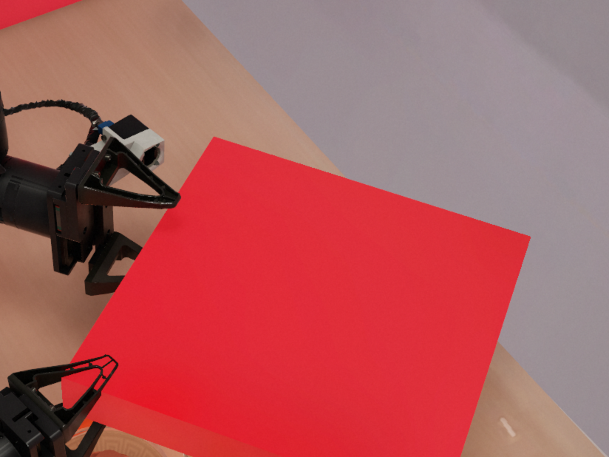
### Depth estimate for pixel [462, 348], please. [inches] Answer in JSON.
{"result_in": 38}

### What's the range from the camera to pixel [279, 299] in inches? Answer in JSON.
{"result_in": 38}

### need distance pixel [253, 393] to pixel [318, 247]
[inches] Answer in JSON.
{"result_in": 6}

